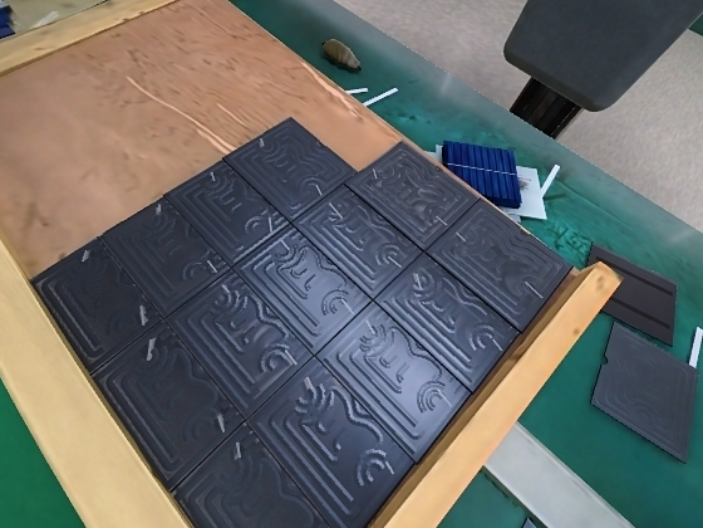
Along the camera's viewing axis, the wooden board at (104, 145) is 236 mm out.
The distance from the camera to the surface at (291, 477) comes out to 149 mm.
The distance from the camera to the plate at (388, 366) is 180 mm.
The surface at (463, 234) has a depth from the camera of 227 mm.
